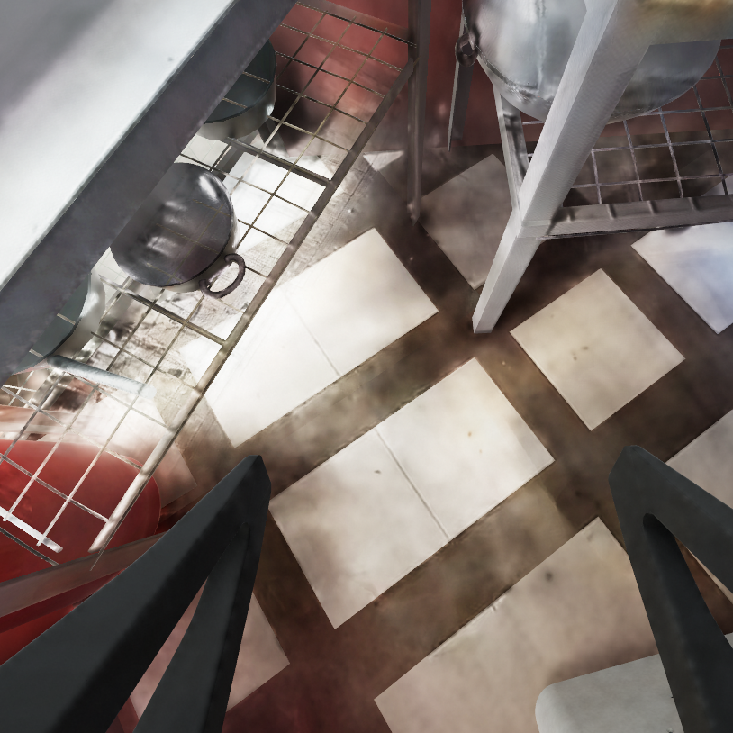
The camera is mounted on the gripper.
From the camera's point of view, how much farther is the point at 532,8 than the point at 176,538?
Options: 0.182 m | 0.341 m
0.341 m
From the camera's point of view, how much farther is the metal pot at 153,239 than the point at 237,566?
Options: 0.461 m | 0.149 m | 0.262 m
0.461 m
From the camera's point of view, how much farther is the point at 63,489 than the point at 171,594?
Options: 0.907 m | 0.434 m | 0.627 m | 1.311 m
0.627 m
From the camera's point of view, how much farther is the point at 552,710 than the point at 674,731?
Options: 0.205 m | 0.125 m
0.125 m
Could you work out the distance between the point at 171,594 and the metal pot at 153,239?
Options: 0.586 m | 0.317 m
0.586 m
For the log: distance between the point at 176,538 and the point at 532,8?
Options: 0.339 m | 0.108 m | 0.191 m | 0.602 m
0.602 m
